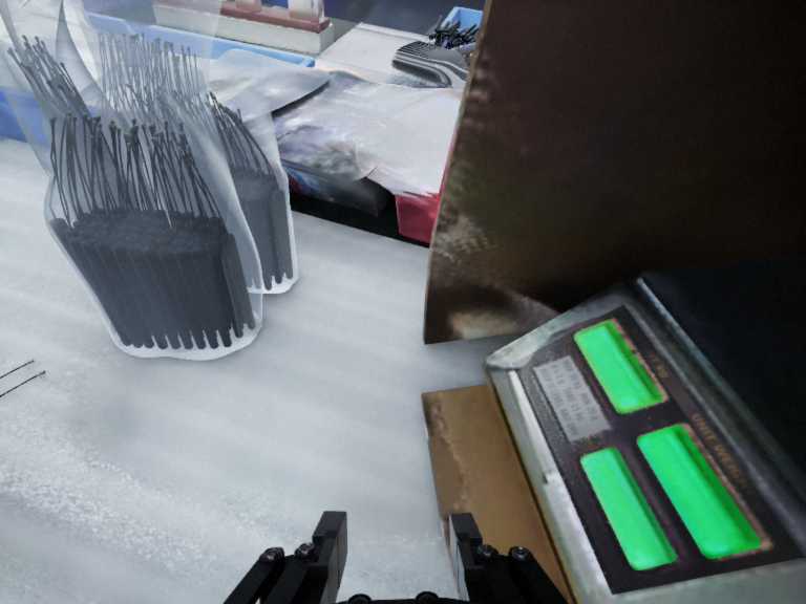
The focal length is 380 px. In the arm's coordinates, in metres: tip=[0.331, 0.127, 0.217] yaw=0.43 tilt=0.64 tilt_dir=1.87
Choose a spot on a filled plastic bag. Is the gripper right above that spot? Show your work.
Filled plastic bag: at (114, 106)
Where the gripper would land: (381, 572)
Error right in the image ~ -0.159 m
Error up in the image ~ 0.187 m
Image right, in the arm's axes = (cos(yaw), sin(yaw)) = (cos(0.43), sin(0.43)) = (0.909, 0.417)
Image up, in the arm's axes = (-sin(yaw), cos(yaw)) = (-0.417, 0.909)
Move = error right * image right + error up * image up = -0.159 * (0.909, 0.417) + 0.187 * (-0.417, 0.909) = (-0.223, 0.104) m
Target = tip + move = (0.331, 0.127) + (-0.223, 0.104) = (0.108, 0.231) m
Distance to move = sqrt((-0.223)**2 + 0.104**2) = 0.246 m
Lined up (within 0.02 m)? 0.246 >= 0.02, so no
